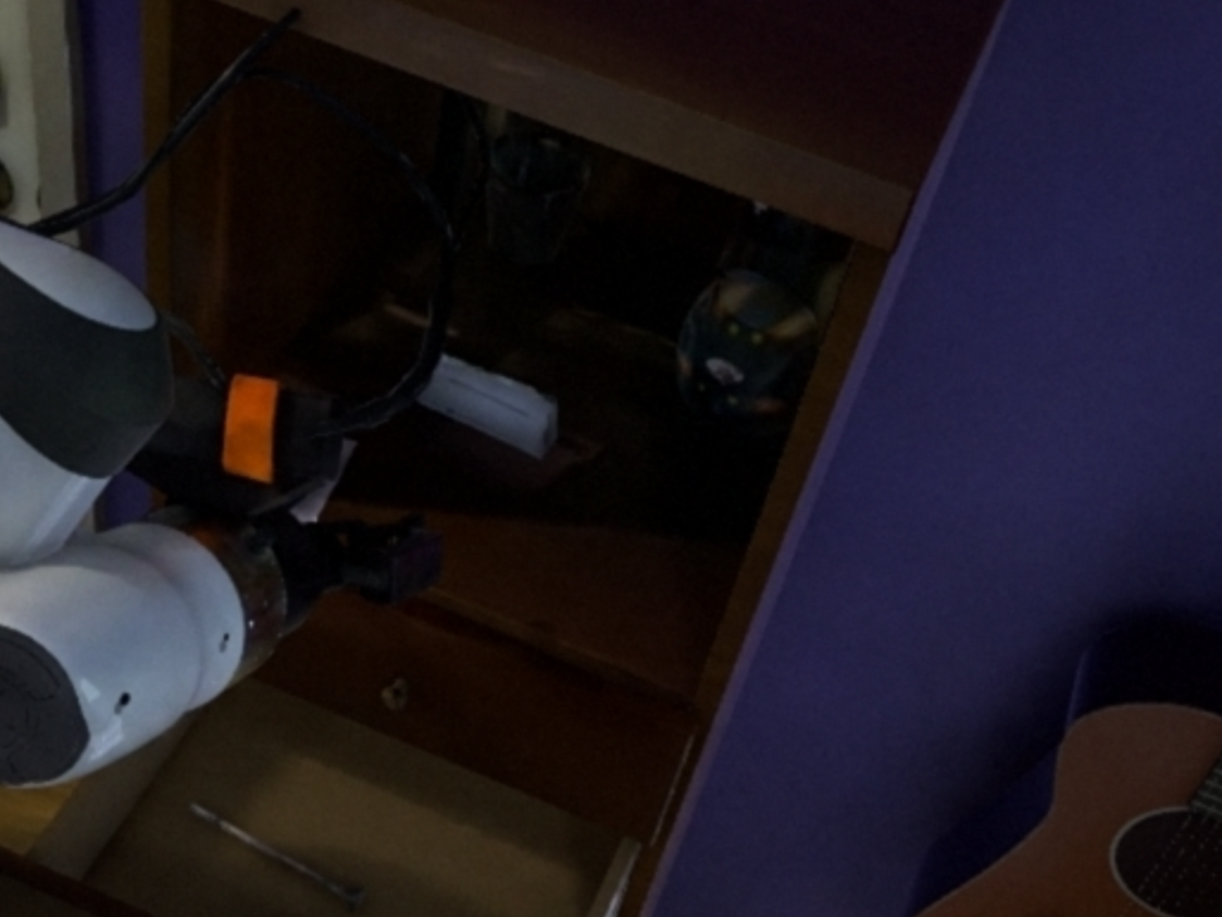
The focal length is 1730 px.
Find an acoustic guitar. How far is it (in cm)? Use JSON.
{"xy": [1180, 894], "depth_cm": 135.3}
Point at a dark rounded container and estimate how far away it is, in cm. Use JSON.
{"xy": [761, 348], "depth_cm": 109.2}
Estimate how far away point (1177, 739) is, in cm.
126.1
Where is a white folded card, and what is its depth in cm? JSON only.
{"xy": [522, 420], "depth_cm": 110.5}
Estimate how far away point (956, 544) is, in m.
1.395
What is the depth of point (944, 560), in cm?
141.1
